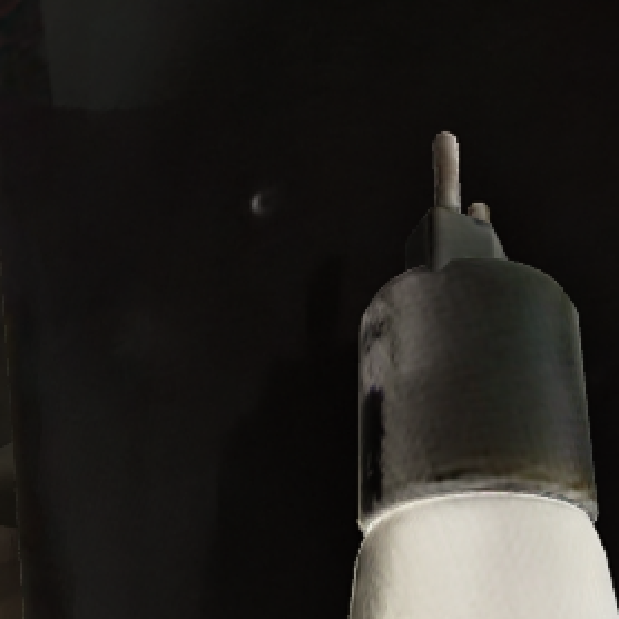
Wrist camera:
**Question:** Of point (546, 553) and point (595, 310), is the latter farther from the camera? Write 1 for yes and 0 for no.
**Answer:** 1

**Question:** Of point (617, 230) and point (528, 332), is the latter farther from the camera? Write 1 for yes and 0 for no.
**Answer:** 0

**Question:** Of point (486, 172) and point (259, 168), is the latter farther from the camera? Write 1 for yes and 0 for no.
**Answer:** 1

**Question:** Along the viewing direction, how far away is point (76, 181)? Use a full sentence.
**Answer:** In this image, the depth of point (76, 181) is roughly 9.3 inches.

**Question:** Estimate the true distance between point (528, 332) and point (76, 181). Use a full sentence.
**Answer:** A string stretched from point (528, 332) to point (76, 181) would measure 5.4 inches.

